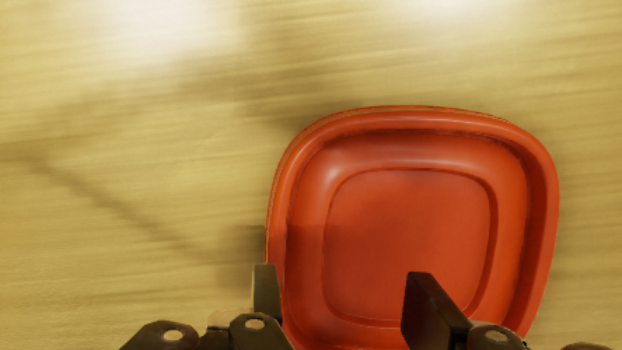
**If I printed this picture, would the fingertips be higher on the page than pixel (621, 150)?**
No.

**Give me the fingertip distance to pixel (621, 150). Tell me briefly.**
Pixel (621, 150) sits 13.4 cm from the gripper's fingertips.

